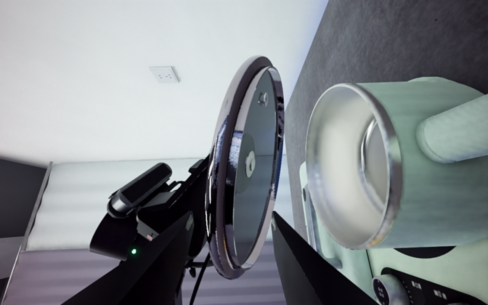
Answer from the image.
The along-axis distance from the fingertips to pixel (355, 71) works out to 32.8 centimetres.
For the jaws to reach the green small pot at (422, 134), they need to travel 11.7 centimetres right, 4.2 centimetres up and 2.8 centimetres forward.
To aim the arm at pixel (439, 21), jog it 23.3 centimetres right and 13.9 centimetres up.
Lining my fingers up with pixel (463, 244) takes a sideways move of 18.2 centimetres right.
